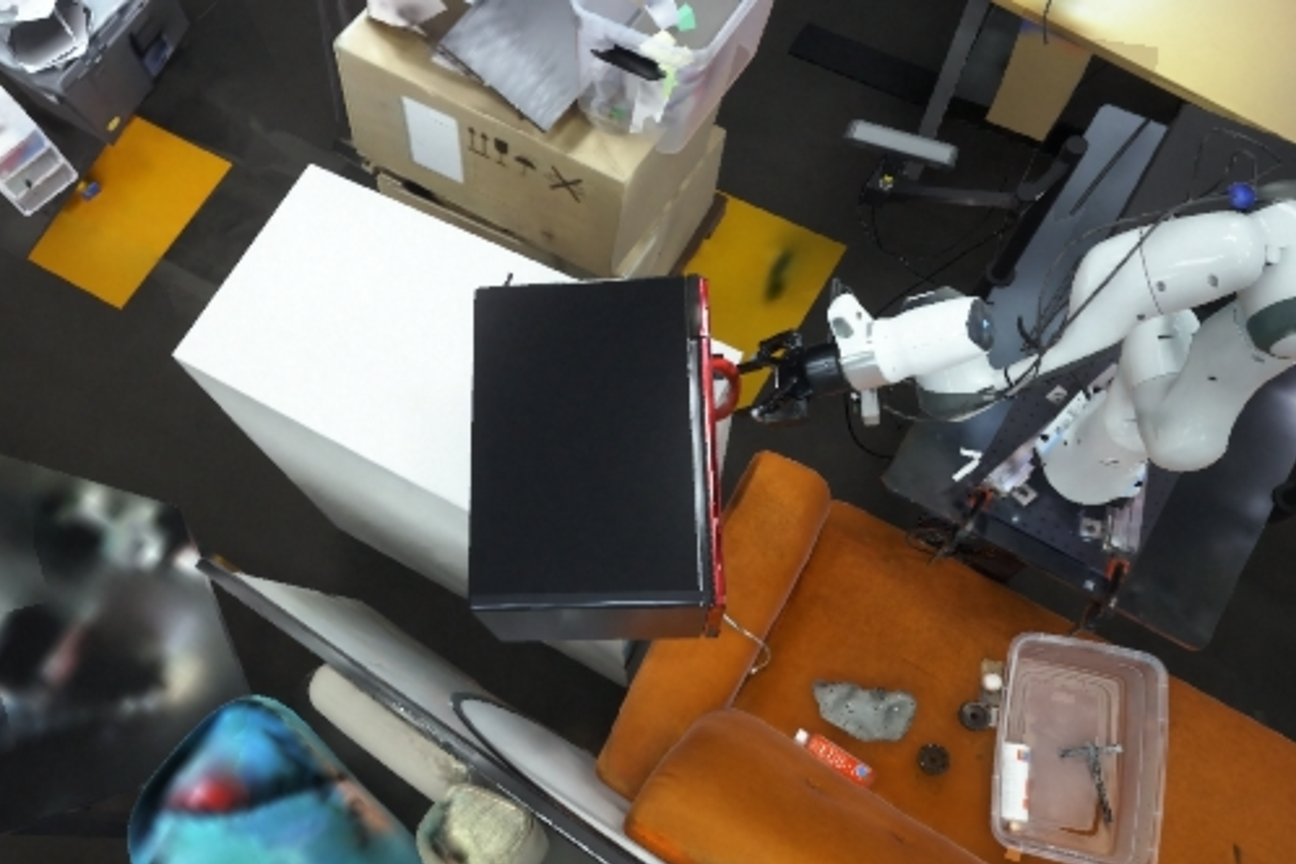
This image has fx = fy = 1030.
Please tell me how long the clear plastic bin seen at (x=1044, y=711) is. In meters, please. Leave out the unit.
=> 0.40
Tell me how wide the black box seen at (x=573, y=540) is. In meters, please. Leave out the unit.
=> 0.33
Which lies at the greater depth: the black box seen at (x=573, y=540) or the clear plastic bin seen at (x=1044, y=711)?
=> clear plastic bin
Estimate the actual length of the black box seen at (x=573, y=540). In meters, please. Leave out the unit.
=> 0.51
How far are the black box seen at (x=573, y=540) and the clear plastic bin seen at (x=1044, y=711) from each other (meters)? Leave out the unit.
=> 1.25
